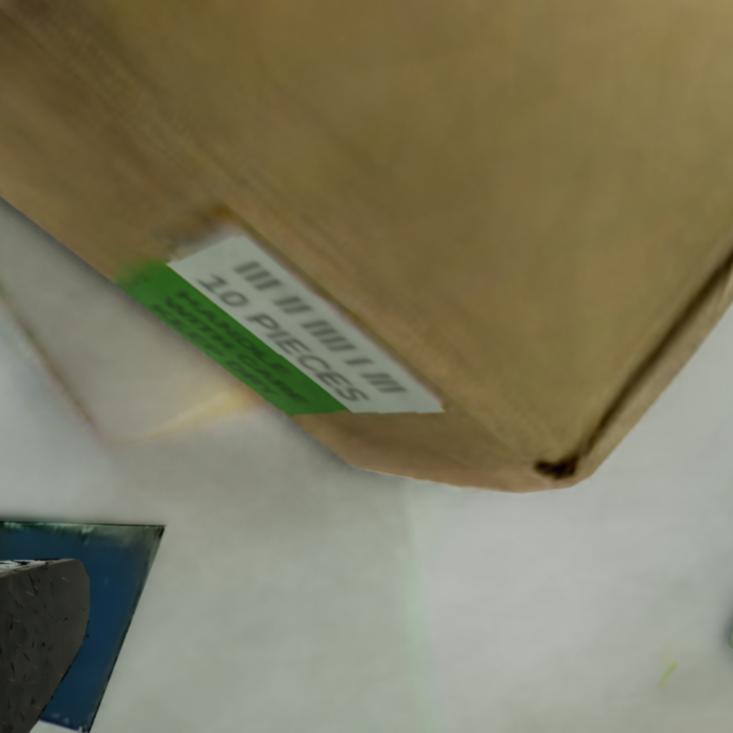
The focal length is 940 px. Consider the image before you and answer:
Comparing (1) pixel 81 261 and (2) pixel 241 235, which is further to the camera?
(1) pixel 81 261

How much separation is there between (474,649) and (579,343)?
0.13 meters

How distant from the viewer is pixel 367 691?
26.0 cm

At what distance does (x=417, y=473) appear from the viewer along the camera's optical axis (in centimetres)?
21.4

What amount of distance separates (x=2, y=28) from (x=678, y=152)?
111mm

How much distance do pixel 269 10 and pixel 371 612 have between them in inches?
6.62

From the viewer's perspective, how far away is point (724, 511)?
11.27 inches

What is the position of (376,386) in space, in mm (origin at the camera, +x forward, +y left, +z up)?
(181, -2, -4)

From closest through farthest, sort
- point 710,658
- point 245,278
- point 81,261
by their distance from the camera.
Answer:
point 245,278
point 81,261
point 710,658

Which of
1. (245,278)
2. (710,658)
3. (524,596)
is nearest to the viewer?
(245,278)

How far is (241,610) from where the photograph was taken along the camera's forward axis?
0.24 meters

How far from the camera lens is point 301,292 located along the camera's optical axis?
16.1 cm

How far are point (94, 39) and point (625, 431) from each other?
0.11m

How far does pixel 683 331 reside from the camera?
173 millimetres

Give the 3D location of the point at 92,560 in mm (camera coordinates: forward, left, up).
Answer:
(224, 65, -46)

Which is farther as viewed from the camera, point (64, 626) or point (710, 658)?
point (710, 658)

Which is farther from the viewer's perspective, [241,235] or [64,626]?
[241,235]

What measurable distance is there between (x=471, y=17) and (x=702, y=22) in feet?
0.14

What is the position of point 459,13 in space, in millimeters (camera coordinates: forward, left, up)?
(145, -15, 55)

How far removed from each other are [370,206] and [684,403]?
159 millimetres

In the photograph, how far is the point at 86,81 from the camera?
0.445ft

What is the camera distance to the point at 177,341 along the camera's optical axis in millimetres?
220

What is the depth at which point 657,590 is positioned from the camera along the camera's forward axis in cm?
28.5
